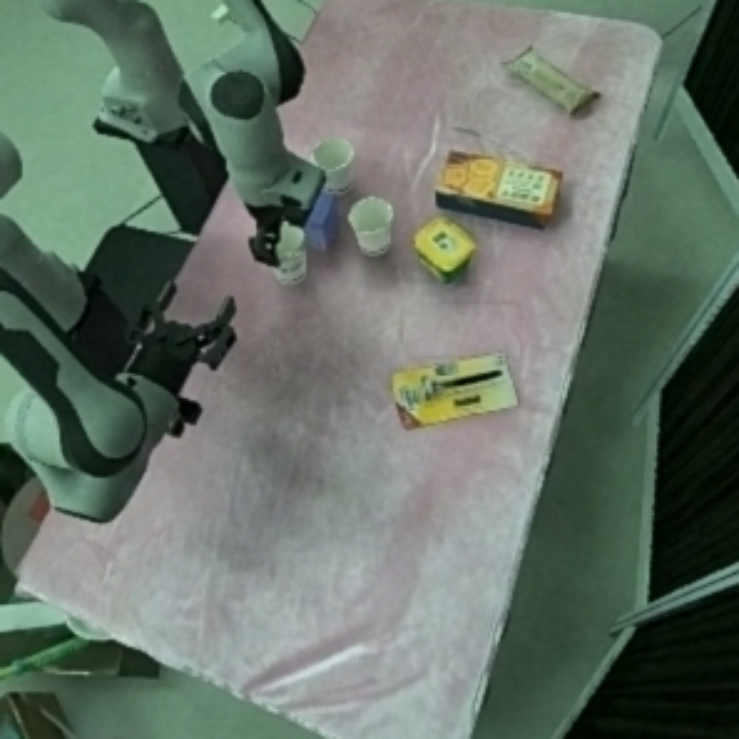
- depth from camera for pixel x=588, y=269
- 4.0 ft
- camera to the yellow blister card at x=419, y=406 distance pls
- 3.7 ft
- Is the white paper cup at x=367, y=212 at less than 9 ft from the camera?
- yes
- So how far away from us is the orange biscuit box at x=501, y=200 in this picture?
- 4.0 ft
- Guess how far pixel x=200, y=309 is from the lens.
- 4.1 ft
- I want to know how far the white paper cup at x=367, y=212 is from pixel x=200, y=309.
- 1.1 ft
